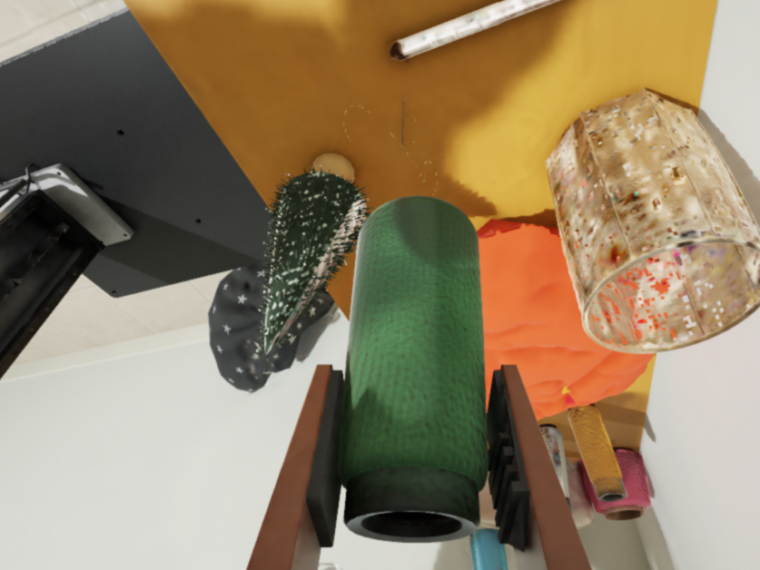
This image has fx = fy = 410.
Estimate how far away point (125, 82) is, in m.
0.622
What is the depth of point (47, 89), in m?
0.630
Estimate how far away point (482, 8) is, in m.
0.217
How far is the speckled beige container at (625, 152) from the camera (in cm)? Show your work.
Physical size ≈ 14.8 cm
Edges: (605, 103), (698, 343)
Size in pixels = √((698 - 605)² + (343 - 103)²) = 257 px
Distance = focal length · physical size / size in pixels = 410 · 14.8 / 257 = 23.6 cm
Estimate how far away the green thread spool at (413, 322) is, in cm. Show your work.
Physical size ≈ 10.3 cm
Edges: (413, 196), (413, 542)
Size in pixels = 542 - 196 = 346 px
Distance = focal length · physical size / size in pixels = 410 · 10.3 / 346 = 12.2 cm
